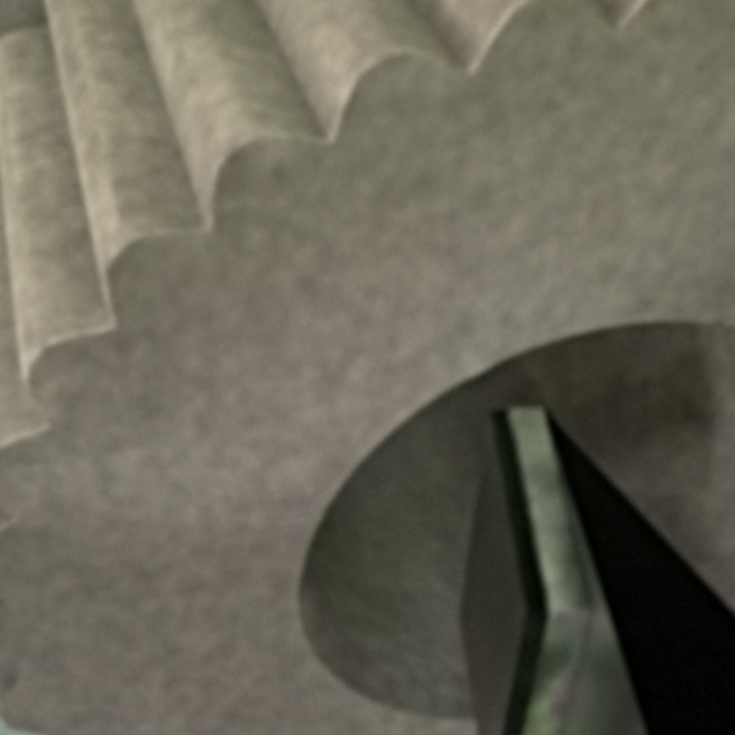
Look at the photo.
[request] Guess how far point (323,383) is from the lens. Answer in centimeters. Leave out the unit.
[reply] 9.4
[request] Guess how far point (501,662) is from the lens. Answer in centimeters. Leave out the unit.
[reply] 10.0
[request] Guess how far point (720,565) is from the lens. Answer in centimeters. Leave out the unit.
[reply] 13.3
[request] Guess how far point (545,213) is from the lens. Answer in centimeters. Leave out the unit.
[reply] 9.0
